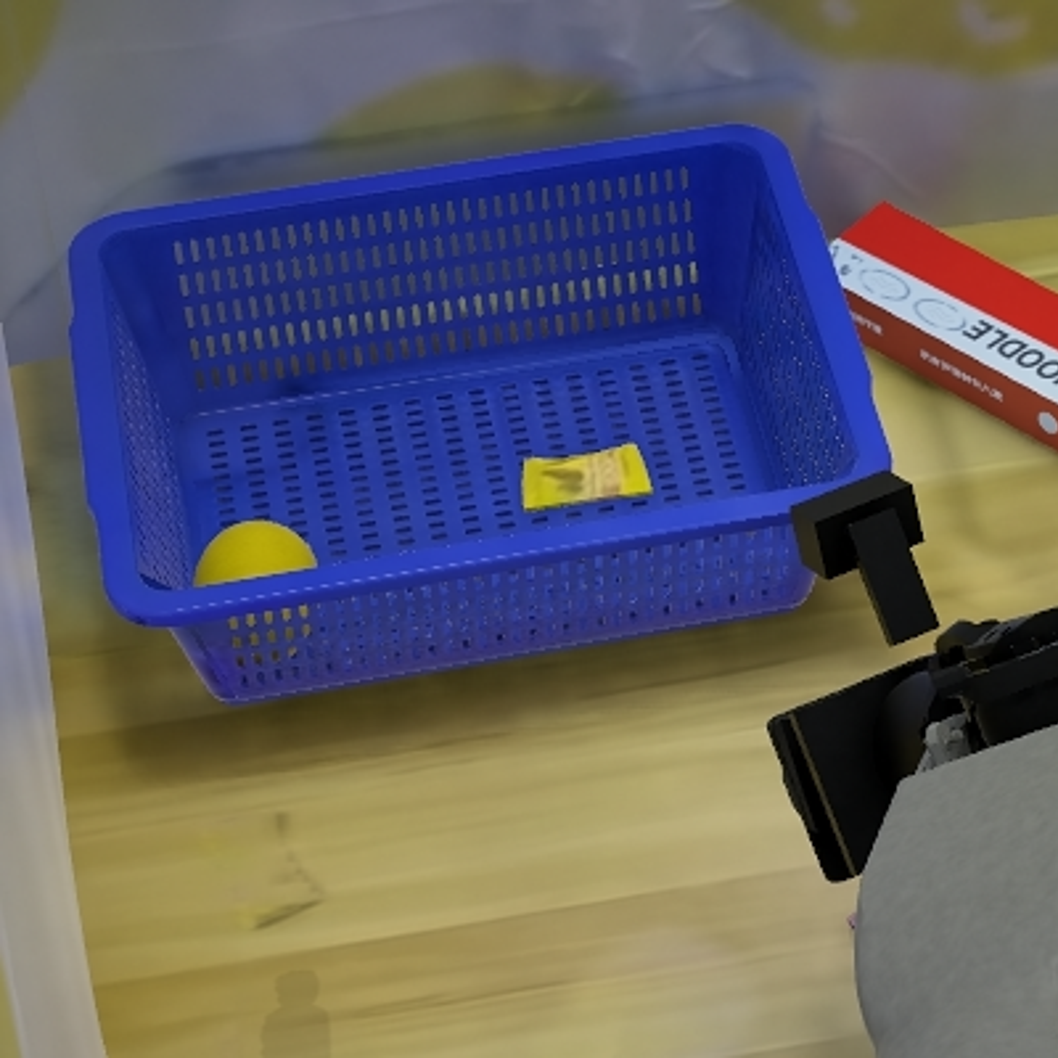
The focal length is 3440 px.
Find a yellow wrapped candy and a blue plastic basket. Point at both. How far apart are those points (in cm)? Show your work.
Yellow wrapped candy: at (575, 488), depth ≈ 164.2 cm
Blue plastic basket: at (371, 488), depth ≈ 164.8 cm
Difference across the image ≈ 9.8 cm
Depth difference = 164.8 - 164.2 = 0.6 cm
Total distance = sqrt(difference across the image^2 + depth difference^2) = sqrt(9.8^2 + 0.6^2) = 9.8 cm
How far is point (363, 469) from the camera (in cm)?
165.6
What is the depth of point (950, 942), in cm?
105.4
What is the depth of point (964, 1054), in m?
1.010
